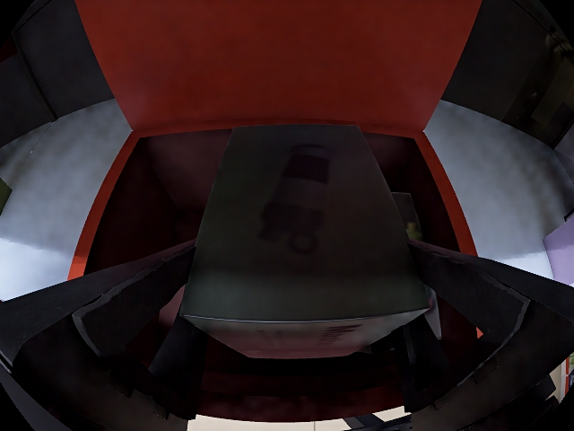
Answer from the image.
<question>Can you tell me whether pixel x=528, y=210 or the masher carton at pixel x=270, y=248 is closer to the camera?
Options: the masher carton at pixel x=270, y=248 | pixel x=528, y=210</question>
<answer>the masher carton at pixel x=270, y=248</answer>
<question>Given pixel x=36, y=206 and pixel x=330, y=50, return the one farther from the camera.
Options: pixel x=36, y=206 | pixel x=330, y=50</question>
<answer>pixel x=36, y=206</answer>
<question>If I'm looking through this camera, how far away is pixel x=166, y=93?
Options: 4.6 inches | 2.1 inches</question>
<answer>4.6 inches</answer>
